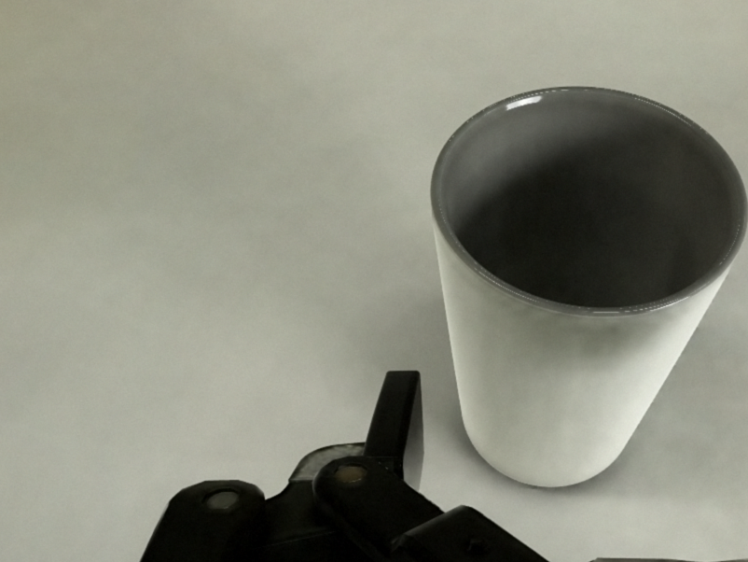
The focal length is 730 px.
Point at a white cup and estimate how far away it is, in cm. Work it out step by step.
Location: (611, 253)
Opposite edges: (462, 419), (650, 99)
Size in pixels = sqrt((650 - 462)**2 + (419 - 99)**2) = 371 px
Actual size ~ 12.2 cm
Depth = focal length * actual size / size in pixels = 730 * 12.2 / 371 = 24.0 cm
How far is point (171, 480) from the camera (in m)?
0.284
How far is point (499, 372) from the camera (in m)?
0.211
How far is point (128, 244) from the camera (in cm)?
34.9
